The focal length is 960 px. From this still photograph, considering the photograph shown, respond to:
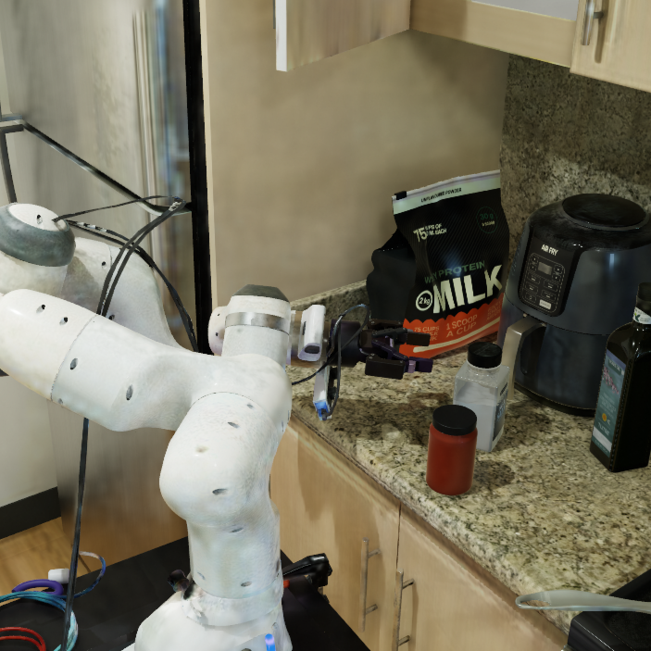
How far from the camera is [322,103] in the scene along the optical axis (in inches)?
65.37

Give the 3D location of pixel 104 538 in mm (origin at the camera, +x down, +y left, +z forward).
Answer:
(515, 535, 2319)

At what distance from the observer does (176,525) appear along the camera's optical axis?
1902mm

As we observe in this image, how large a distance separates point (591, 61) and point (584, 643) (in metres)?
0.786

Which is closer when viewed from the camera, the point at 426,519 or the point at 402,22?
the point at 426,519

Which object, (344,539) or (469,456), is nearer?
(469,456)

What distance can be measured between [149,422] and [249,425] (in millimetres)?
141

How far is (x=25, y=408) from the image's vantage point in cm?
263.1

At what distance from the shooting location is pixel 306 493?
1.823 meters

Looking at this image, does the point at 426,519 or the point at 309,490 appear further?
the point at 309,490

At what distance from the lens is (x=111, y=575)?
145.2 cm

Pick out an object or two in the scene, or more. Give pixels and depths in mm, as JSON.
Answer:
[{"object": "frying pan", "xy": [574, 597], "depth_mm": 1075}, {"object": "container", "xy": [470, 386], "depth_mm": 1512}, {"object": "dark oil bottle", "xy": [635, 408], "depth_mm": 1454}]

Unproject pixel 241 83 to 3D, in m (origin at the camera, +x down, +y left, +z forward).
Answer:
(-0.393, 0.137, 1.551)

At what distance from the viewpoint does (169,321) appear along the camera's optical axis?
5.553 ft

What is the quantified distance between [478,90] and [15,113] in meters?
0.982

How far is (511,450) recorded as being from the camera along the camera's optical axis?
156.0 centimetres

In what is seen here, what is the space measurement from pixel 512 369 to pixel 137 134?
73.6 cm

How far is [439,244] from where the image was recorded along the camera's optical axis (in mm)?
1771
